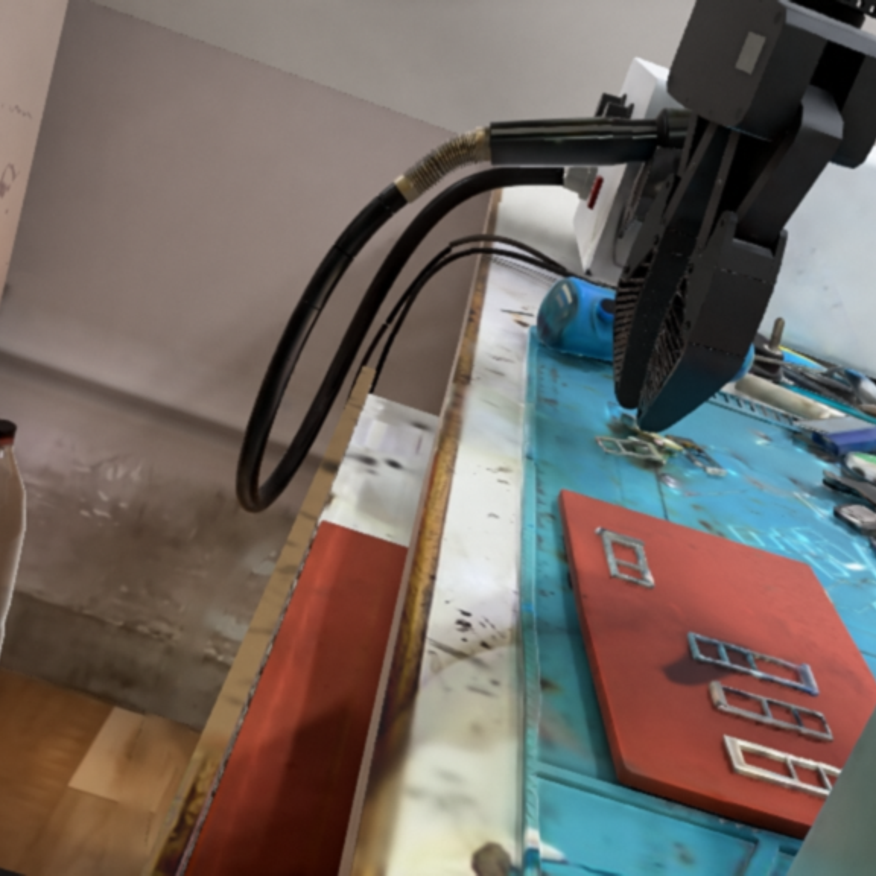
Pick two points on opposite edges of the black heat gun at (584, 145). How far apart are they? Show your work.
Physical span ≈ 2.9 cm
Opposite edges: (582, 117), (586, 167)
Span in the image = √((586 − 582)² + (167 − 117)²) = 50 px
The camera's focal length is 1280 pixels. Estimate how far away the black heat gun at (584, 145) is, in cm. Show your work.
Depth = focal length × physical span ÷ span in the image = 1280 × 2.9 ÷ 50 = 74.2 cm
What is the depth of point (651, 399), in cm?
51.4
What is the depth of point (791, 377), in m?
0.774
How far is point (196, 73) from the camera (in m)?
1.280
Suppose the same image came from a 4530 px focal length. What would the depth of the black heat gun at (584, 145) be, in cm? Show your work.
Depth = focal length × physical span ÷ span in the image = 4530 × 2.9 ÷ 50 = 262.7 cm
